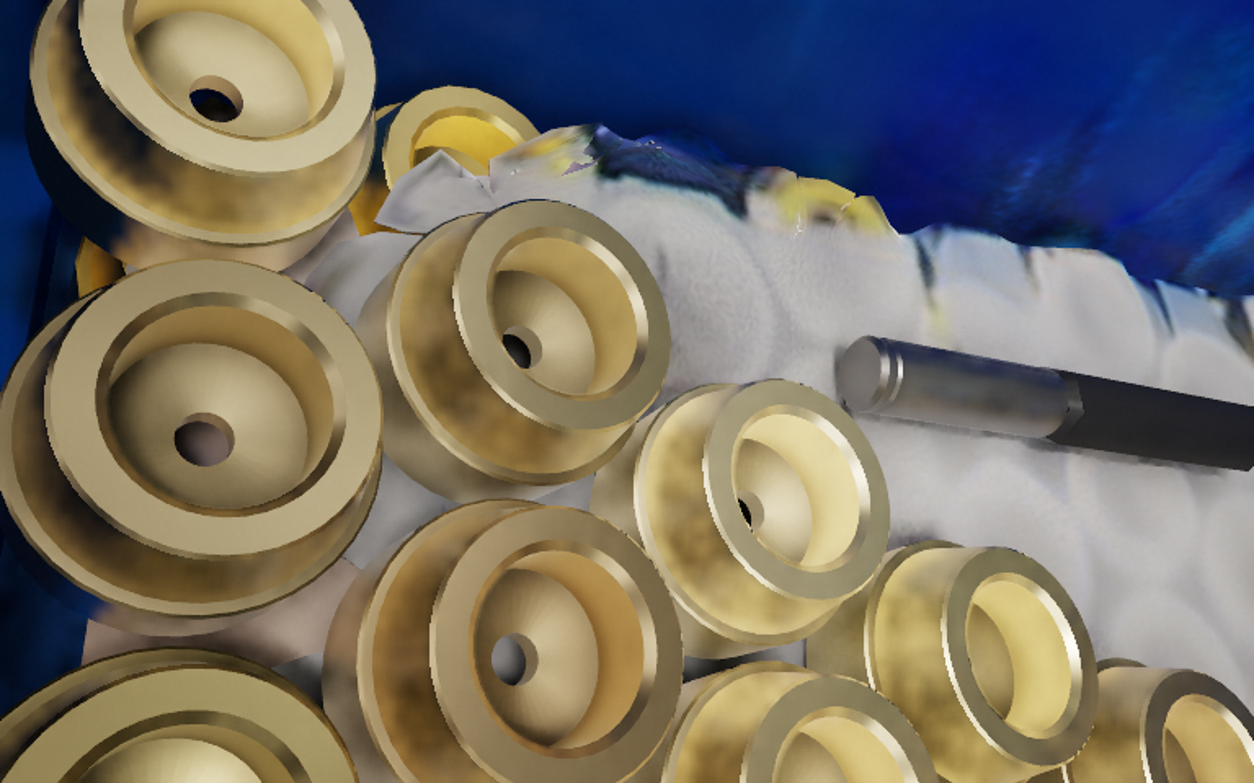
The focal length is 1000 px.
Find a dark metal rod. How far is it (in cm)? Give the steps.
Position in the image: (941, 389)
Endpoints: (1042, 440), (1053, 368)
Span in pixels = sqrt((1053 - 1042)^2 + (440 - 368)^2) = 73 px
Actual span: about 1.4 cm
Distance = focal length * actual span / span in pixels = 1000 * 1.4 / 73 = 19.2 cm
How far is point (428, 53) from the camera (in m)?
0.17
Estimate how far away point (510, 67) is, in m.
0.17
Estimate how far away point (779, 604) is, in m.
0.13
